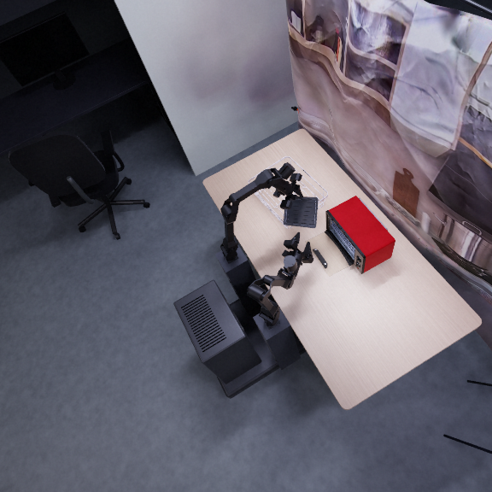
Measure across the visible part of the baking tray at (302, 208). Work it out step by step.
True size ~ 15.0 cm
Edge pixels: (299, 226), (301, 196)
Size in pixels = sqrt((301 - 299)**2 + (226 - 196)**2) = 30 px
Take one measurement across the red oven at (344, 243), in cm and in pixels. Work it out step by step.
True size ~ 36.8 cm
Edge pixels: (318, 261), (379, 220)
Size in pixels = sqrt((379 - 318)**2 + (261 - 220)**2) = 73 px
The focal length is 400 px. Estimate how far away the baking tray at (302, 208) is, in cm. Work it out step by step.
Depth = focal length * true size / size in pixels = 400 * 15.0 / 30 = 200.0 cm
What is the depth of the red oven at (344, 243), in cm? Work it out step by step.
Depth = focal length * true size / size in pixels = 400 * 36.8 / 73 = 201.6 cm
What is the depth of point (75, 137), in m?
2.524
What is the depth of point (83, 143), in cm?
258.8
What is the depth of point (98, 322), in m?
3.004
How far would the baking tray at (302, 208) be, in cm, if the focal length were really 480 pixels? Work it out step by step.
Depth = focal length * true size / size in pixels = 480 * 15.0 / 30 = 240.0 cm
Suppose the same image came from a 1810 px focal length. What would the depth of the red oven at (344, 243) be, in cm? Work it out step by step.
Depth = focal length * true size / size in pixels = 1810 * 36.8 / 73 = 912.4 cm
